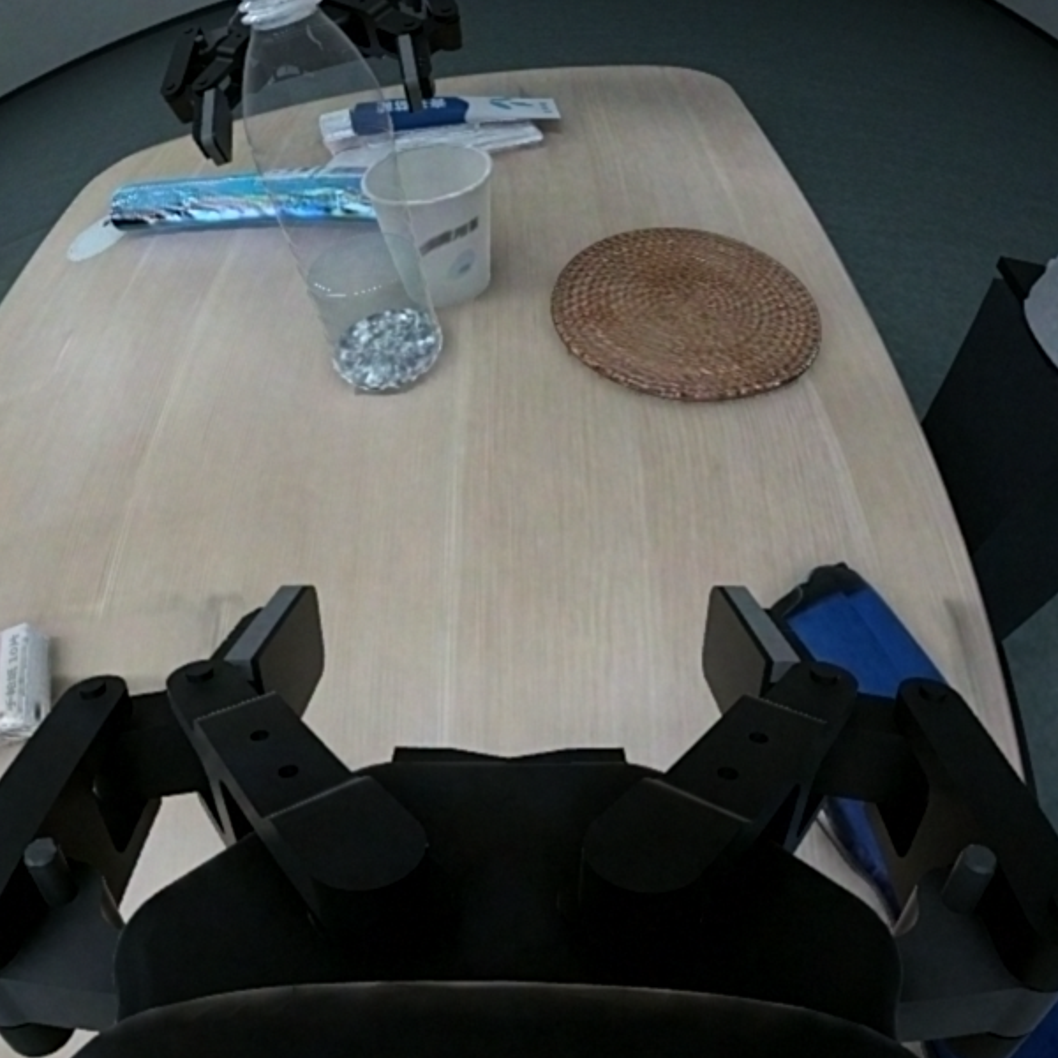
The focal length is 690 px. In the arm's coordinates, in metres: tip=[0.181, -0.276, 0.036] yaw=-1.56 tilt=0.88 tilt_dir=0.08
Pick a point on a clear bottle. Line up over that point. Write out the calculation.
Clear bottle: at (327, 175)
Spot straight below the gripper: (541, 746)
Offset right in the image ≈ -0.072 m
Offset up in the image ≈ 0.187 m
Image right, in the arm's axes = (cos(yaw), sin(yaw)) = (cos(-1.56), sin(-1.56)) = (0.011, -1.000)
Image up, in the arm's axes = (-sin(yaw), cos(yaw)) = (1.000, 0.011)
Move = offset right × image right + offset up × image up = -0.072 × (0.011, -1.000) + 0.187 × (1.000, 0.011) = (0.186, 0.074) m
Target = tip + move = (0.181, -0.276) + (0.186, 0.074) = (0.367, -0.202) m
Length of the move = √(0.186² + 0.074²) = 0.200 m
Lined up before moving (within 0.02 m)? 0.200 ≥ 0.02, so no
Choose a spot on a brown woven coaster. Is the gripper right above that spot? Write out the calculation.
Brown woven coaster: at (623, 311)
Spot straight below the gripper: (541, 746)
Offset right in the image ≈ 0.051 m
Offset up in the image ≈ 0.237 m
Image right, in the arm's axes = (cos(yaw), sin(yaw)) = (cos(-1.56), sin(-1.56)) = (0.011, -1.000)
Image up, in the arm's axes = (-sin(yaw), cos(yaw)) = (1.000, 0.011)
Move = offset right × image right + offset up × image up = 0.051 × (0.011, -1.000) + 0.237 × (1.000, 0.011) = (0.238, -0.048) m
Target = tip + move = (0.181, -0.276) + (0.238, -0.048) = (0.419, -0.324) m
Length of the move = √(0.238² + (-0.048)²) = 0.243 m
Lined up (within 0.02 m)? 0.243 ≥ 0.02, so no
